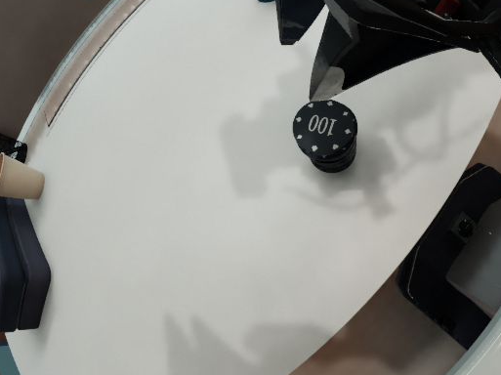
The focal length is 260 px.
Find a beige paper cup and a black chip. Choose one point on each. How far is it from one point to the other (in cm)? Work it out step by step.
Beige paper cup: at (11, 182), depth ≈ 28.6 cm
Black chip: at (314, 119), depth ≈ 15.8 cm
Difference in the image plane ≈ 43.8 cm
Depth difference = 28.6 - 15.8 = 12.8 cm
Total distance = sqrt(difference in the image plane^2 + depth difference^2) = sqrt(43.8^2 + 12.8^2) = 45.6 cm
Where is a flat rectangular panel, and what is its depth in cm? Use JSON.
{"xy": [51, 108], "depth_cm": 41.0}
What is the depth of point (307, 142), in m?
0.157
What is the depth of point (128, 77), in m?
0.320
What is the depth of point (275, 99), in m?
0.229
